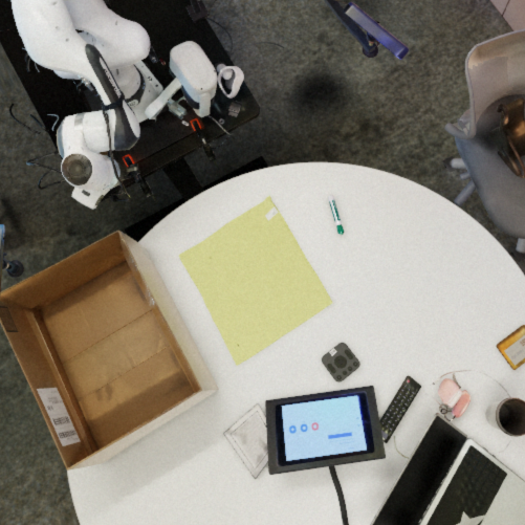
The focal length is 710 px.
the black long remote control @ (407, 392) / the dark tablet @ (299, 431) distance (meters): 0.31
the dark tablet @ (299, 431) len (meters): 0.30
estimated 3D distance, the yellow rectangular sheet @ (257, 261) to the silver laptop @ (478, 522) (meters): 0.90
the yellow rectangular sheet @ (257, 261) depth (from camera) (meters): 2.07
